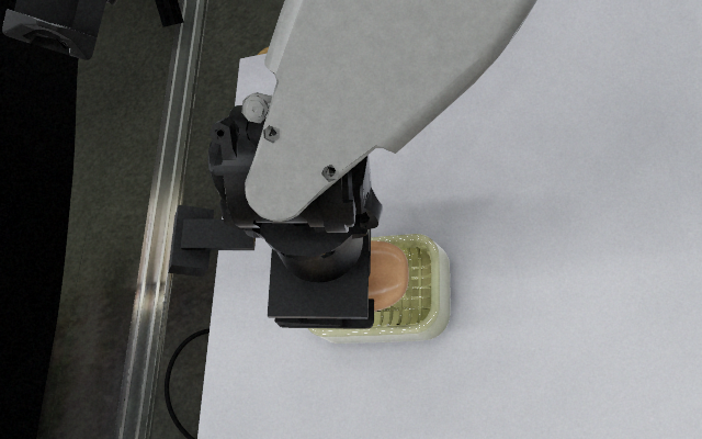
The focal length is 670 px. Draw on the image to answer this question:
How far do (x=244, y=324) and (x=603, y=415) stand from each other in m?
0.329

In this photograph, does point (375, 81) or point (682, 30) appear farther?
point (682, 30)

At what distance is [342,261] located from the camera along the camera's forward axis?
415 mm

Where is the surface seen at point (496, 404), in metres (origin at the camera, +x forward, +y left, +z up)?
(0.531, -0.115, -0.146)

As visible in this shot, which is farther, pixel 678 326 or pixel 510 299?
pixel 510 299

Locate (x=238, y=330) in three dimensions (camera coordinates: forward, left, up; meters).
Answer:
(0.646, 0.108, -0.107)

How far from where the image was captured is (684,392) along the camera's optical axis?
48.2cm

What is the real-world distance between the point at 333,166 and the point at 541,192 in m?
0.330

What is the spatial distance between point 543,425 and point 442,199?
0.209 m

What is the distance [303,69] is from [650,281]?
0.363m

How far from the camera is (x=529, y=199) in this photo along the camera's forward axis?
57.4 centimetres

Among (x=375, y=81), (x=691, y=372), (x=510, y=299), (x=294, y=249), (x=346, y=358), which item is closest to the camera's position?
(x=375, y=81)

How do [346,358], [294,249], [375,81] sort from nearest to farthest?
1. [375,81]
2. [294,249]
3. [346,358]

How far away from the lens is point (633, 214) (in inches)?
21.10

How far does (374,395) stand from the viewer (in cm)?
57.2

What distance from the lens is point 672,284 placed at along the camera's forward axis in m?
0.508

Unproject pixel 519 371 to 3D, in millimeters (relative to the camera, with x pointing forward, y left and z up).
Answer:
(532, -133, -120)

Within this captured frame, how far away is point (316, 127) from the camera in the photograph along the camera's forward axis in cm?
28.3

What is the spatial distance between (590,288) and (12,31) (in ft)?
1.613

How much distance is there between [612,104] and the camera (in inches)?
22.50

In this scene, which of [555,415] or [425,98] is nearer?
[425,98]

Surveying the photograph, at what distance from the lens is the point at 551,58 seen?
1.994 feet

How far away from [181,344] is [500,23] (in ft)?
4.056
